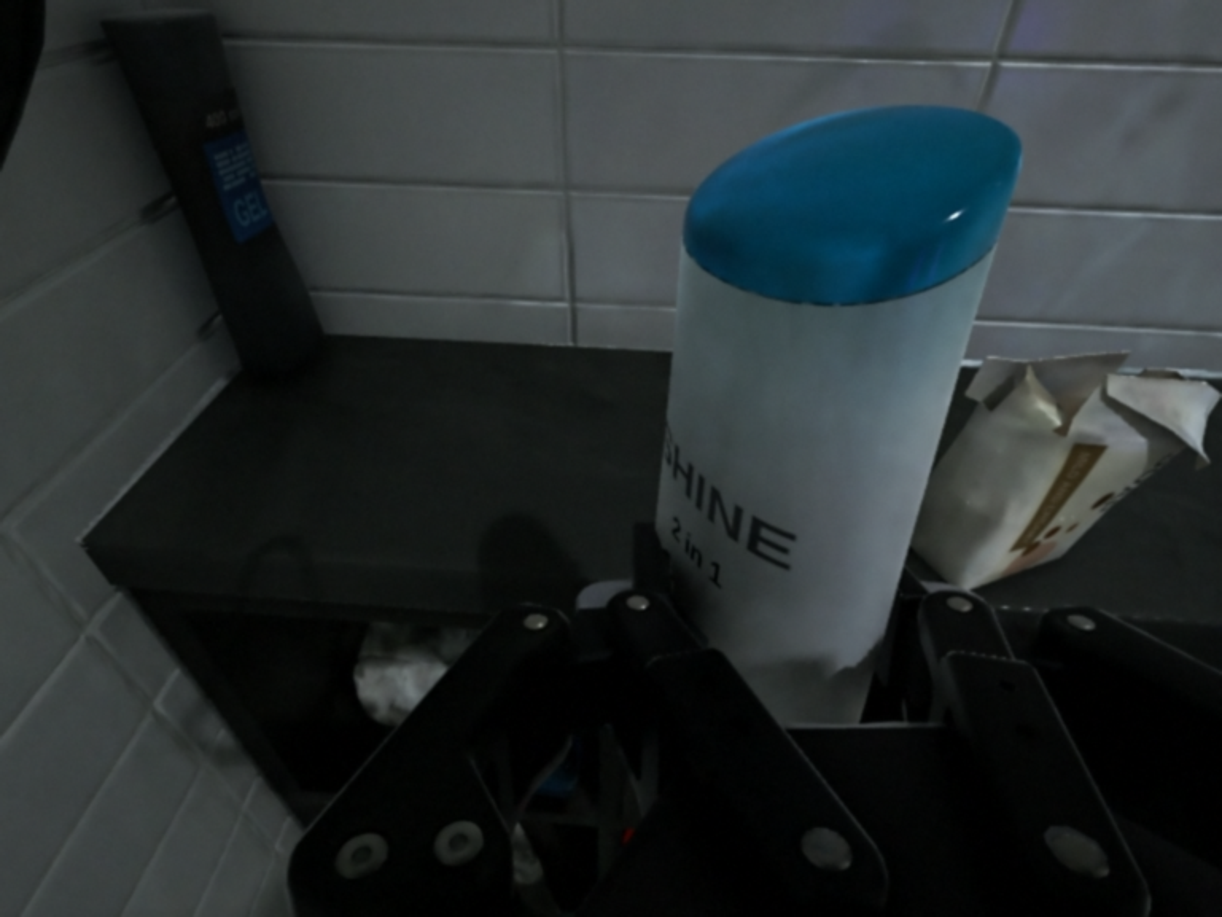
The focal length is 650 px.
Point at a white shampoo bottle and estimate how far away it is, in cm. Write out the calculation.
Position in the image: (801, 564)
Opposite edges: (673, 356), (940, 434)
Apparent size = √((940 - 673)² + (434 - 356)²) = 278 px
True size ≈ 4.5 cm
Depth = focal length · true size / apparent size = 650 · 4.5 / 278 = 10.5 cm
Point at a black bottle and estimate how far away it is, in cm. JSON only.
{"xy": [164, 48], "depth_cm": 31.2}
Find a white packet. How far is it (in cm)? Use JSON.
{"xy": [1073, 468], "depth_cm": 25.7}
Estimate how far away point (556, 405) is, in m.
0.41
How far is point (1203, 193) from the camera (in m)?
0.37
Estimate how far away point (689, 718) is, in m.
0.08
